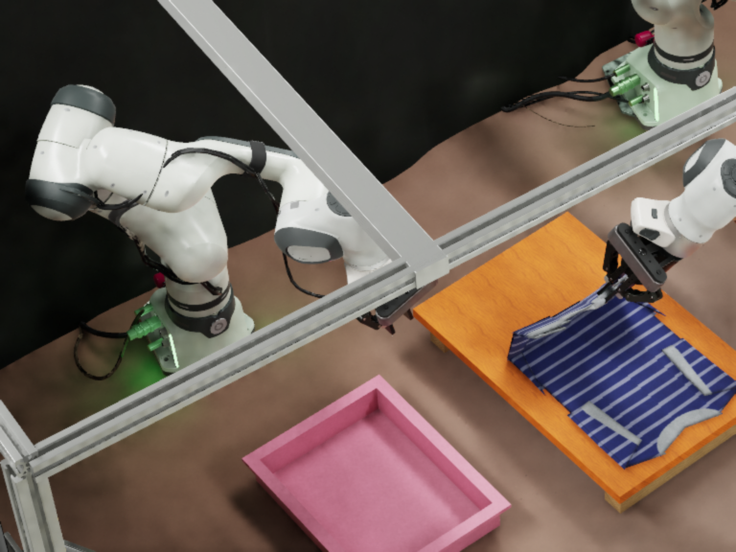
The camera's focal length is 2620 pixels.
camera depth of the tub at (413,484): 4.46 m
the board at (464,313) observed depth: 4.61 m
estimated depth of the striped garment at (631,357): 4.51 m
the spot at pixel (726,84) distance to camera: 5.07 m
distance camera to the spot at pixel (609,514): 4.40 m
